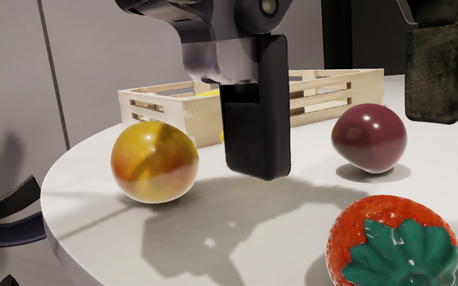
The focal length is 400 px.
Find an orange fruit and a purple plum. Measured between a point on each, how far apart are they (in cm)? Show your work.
Orange fruit: pixel (170, 173), depth: about 25.4 cm
Purple plum: pixel (381, 136), depth: about 26.4 cm
Gap in the image plane: about 14.1 cm
Depth gap = 26.4 - 25.4 = 1.0 cm
Total distance = sqrt(gap in the image plane^2 + depth gap^2) = sqrt(14.1^2 + 1.0^2) = 14.1 cm
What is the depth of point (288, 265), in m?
0.182
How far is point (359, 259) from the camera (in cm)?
12.5
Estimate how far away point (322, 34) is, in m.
1.542
